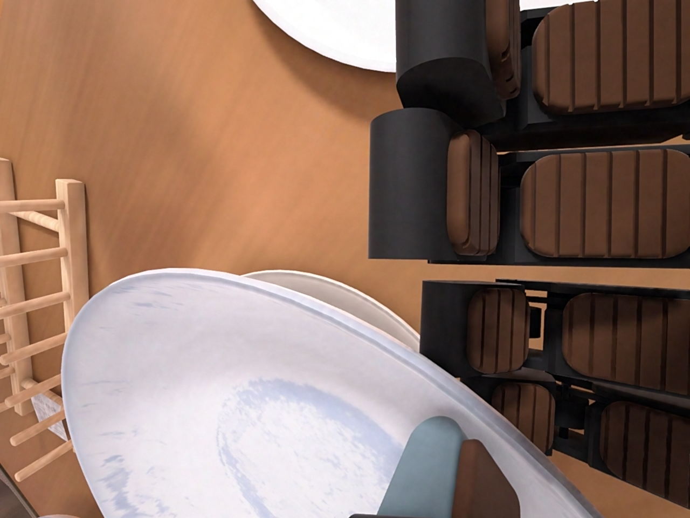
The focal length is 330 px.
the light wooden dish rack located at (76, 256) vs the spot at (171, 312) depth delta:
0.178 metres
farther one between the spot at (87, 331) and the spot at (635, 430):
the spot at (87, 331)
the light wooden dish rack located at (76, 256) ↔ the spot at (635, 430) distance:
0.367 metres
